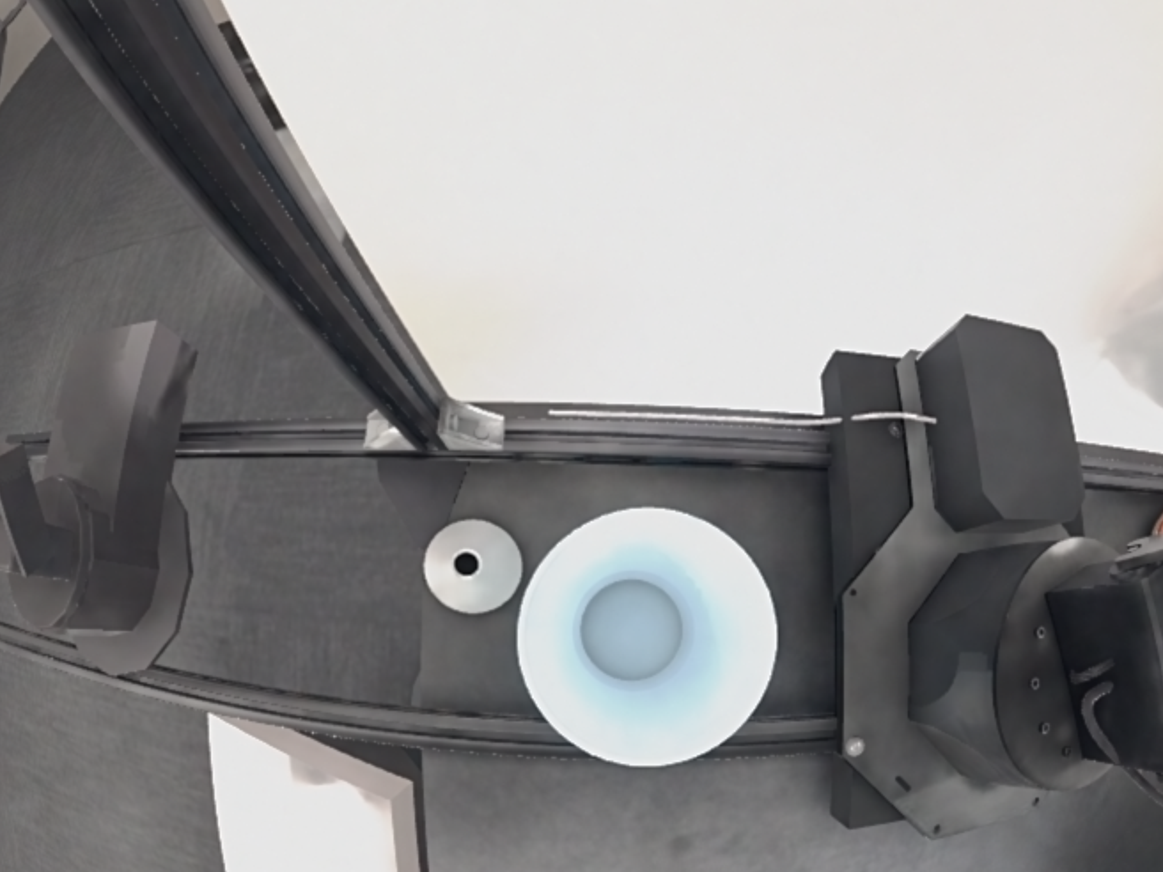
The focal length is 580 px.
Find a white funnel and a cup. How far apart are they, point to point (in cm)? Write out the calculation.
White funnel: at (479, 536), depth ≈ 30.6 cm
Cup: at (671, 660), depth ≈ 31.0 cm
Gap in the image plane ≈ 12.5 cm
Depth gap = 31.0 - 30.6 = 0.4 cm
Total distance = sqrt(gap in the image plane^2 + depth gap^2) = sqrt(12.5^2 + 0.4^2) = 12.5 cm
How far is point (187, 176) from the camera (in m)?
0.084
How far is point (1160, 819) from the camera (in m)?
0.310
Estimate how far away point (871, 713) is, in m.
0.269
